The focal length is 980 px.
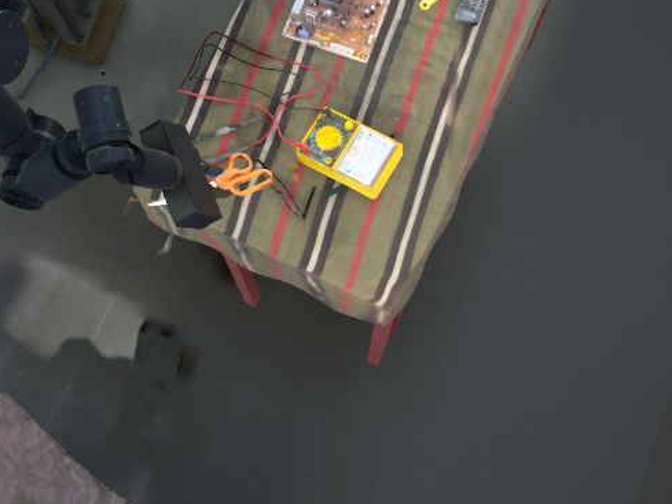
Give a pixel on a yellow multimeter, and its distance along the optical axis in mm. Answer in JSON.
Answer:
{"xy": [345, 144], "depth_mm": 1664}

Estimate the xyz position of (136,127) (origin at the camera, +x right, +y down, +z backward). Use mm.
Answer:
(-426, -267, -2100)

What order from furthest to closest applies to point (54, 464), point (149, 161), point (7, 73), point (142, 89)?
point (142, 89)
point (54, 464)
point (149, 161)
point (7, 73)

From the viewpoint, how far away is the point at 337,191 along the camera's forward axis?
167.9cm

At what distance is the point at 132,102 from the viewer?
2.114 meters

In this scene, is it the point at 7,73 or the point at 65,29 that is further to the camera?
the point at 65,29

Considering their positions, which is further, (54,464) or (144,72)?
(144,72)

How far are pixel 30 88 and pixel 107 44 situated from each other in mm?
191

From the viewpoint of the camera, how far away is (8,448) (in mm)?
1968

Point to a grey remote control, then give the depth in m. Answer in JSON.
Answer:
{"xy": [467, 4], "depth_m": 1.754}

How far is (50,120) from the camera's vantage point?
5.090 ft

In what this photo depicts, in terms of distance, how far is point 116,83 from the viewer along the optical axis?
212.5 centimetres

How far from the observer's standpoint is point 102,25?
7.030 ft

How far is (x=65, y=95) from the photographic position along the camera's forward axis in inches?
83.42

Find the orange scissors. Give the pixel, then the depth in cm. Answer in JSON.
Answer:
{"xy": [228, 177], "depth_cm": 161.9}

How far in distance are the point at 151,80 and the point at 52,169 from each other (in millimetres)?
788

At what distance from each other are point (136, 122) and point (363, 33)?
1.961ft

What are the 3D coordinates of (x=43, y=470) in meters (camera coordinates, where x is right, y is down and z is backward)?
(-0.585, 0.436, -1.957)

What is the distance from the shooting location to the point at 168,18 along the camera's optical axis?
7.094ft

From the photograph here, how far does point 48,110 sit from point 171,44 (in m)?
0.299
